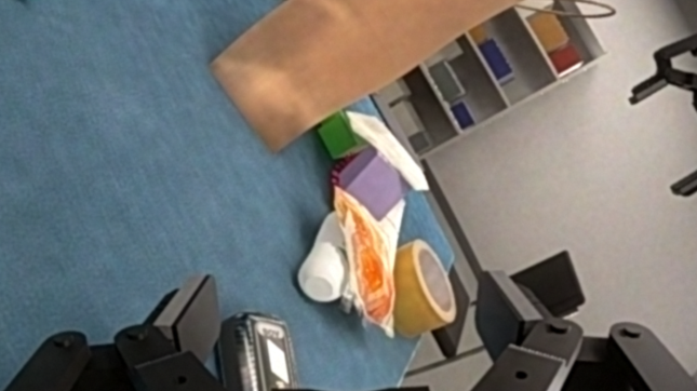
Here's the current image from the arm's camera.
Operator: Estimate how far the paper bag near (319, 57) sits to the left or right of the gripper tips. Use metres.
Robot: 0.021 meters to the left
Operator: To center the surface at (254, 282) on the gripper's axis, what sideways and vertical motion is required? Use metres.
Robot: 0.062 meters to the left, 0.064 meters down
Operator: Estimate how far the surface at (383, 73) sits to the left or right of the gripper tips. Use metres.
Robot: 0.031 meters to the right
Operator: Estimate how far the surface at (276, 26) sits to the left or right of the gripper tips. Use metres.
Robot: 0.057 meters to the left
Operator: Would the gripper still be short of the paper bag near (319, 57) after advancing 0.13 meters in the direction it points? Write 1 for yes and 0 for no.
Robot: 1
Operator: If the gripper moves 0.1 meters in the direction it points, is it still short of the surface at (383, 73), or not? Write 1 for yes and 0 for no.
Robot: 1
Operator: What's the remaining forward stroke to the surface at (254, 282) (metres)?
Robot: about 0.150 meters
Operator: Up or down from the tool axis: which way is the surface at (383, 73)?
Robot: up
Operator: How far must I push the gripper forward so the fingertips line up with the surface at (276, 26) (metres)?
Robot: about 0.246 meters
